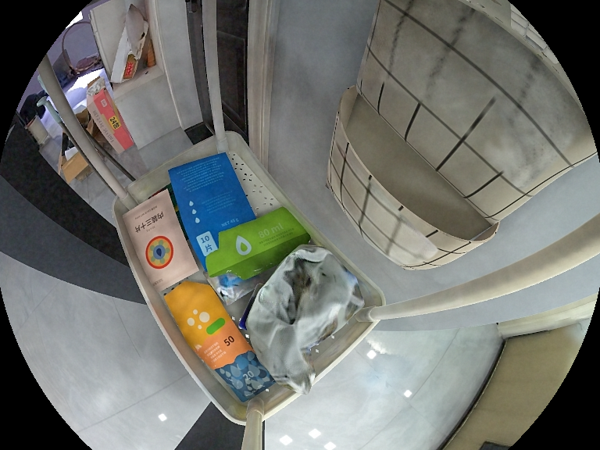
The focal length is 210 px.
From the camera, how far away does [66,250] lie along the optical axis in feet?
0.745

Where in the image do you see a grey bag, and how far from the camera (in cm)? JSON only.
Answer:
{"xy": [316, 283], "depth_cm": 24.6}

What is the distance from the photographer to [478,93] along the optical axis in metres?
0.061

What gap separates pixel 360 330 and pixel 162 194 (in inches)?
12.92

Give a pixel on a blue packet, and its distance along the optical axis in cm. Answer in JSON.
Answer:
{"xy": [208, 214], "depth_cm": 26.6}

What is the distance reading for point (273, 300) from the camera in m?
0.218

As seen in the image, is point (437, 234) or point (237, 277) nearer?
point (437, 234)

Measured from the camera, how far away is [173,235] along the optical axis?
0.811 feet

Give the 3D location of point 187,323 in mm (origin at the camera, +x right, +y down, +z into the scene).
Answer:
(-139, 121, 214)

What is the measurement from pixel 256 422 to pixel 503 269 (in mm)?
224

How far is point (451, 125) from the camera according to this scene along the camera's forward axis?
3.39 inches

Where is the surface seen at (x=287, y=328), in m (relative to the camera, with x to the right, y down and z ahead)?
(-0.013, 0.113, 0.211)

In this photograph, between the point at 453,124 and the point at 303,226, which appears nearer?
the point at 453,124

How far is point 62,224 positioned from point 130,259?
21.3cm

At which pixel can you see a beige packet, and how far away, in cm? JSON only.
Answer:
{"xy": [166, 246], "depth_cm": 24.1}

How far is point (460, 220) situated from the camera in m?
0.166

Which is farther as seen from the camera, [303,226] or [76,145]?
[76,145]

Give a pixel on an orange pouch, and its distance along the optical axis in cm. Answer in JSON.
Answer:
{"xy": [211, 341], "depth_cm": 20.9}

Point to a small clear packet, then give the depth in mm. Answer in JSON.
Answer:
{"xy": [229, 294], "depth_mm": 237}

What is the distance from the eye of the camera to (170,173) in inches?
10.95

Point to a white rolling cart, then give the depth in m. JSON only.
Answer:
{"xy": [531, 267], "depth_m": 0.054}

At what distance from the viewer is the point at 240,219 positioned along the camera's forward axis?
0.278m

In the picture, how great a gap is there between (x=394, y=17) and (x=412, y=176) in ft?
0.501
